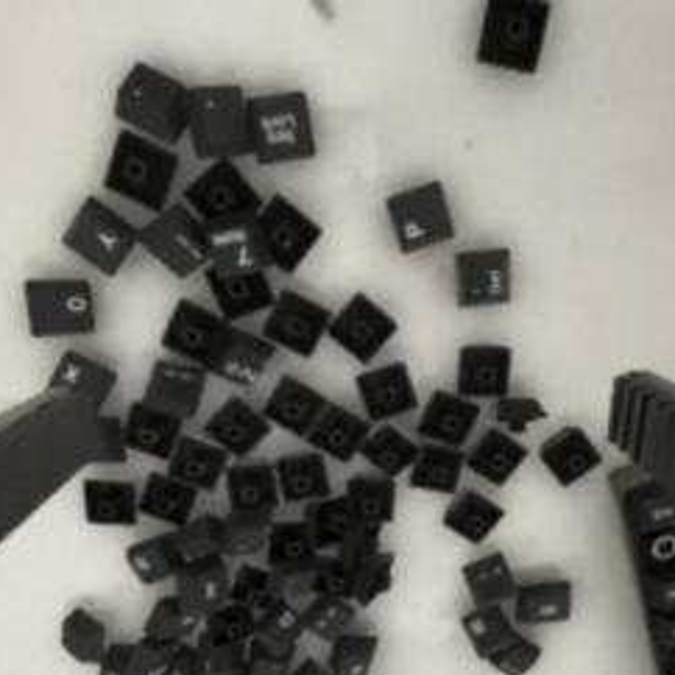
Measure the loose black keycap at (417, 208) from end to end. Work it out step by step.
Real size ≈ 1.8 cm
Endpoints: (411, 189), (430, 245)
Apparent size = √((430 − 411)² + (245 − 189)²) = 59 px
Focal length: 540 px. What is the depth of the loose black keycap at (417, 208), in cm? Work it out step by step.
Depth = focal length × real size ÷ apparent size = 540 × 1.8 ÷ 59 = 16.5 cm
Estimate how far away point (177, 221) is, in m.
0.164
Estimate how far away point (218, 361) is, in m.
0.178
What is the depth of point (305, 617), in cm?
21.8
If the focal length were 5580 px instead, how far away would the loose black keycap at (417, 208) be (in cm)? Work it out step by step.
Depth = focal length × real size ÷ apparent size = 5580 × 1.8 ÷ 59 = 170.2 cm
